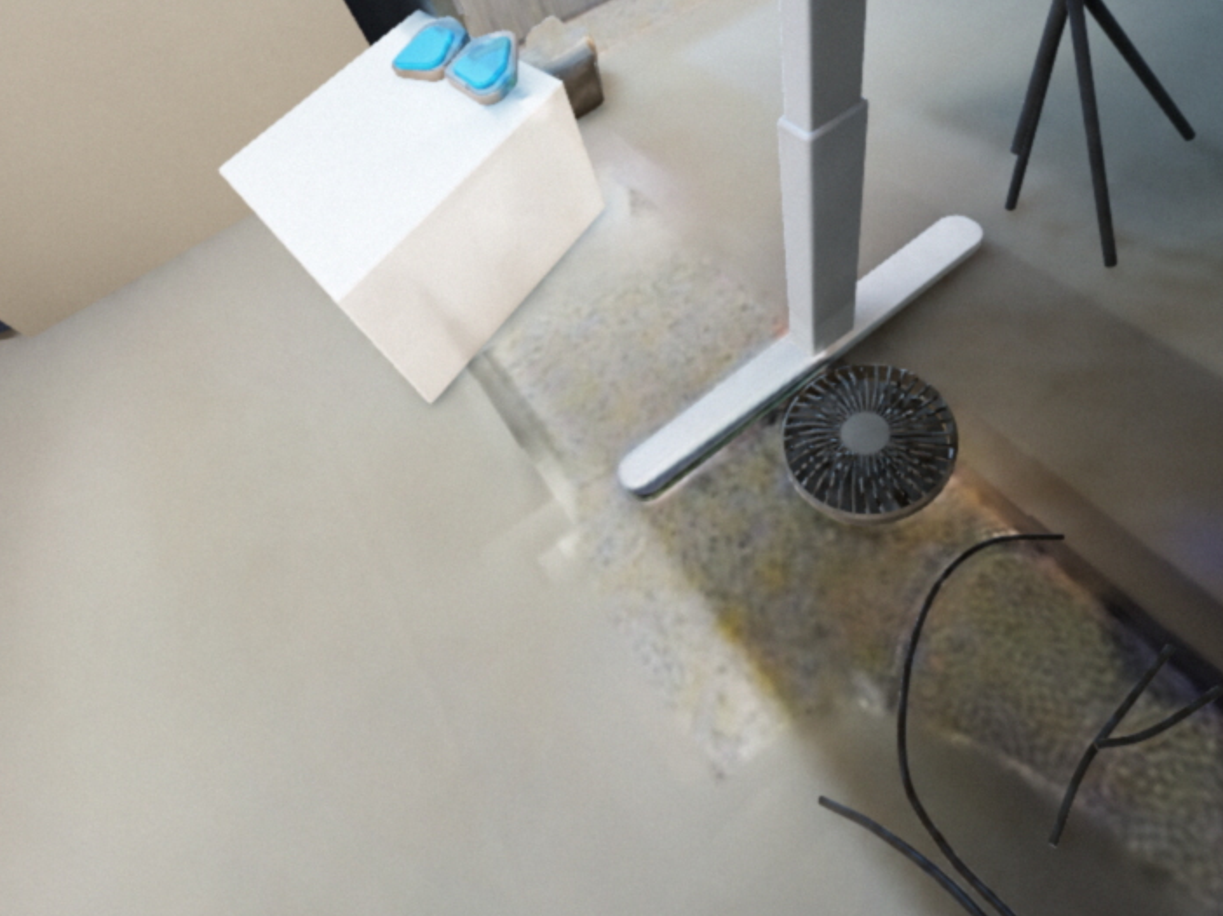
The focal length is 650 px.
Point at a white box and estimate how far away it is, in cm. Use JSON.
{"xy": [446, 241], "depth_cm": 95.5}
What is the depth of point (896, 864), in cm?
63.1
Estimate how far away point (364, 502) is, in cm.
97.8
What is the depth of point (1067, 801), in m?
0.616
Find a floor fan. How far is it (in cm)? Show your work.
Position in the image: (880, 448)
Edge pixels: (780, 444), (958, 444)
Size in pixels = 958 - 780 = 178 px
Real size: about 20.7 cm
Depth = focal length * real size / size in pixels = 650 * 20.7 / 178 = 75.6 cm
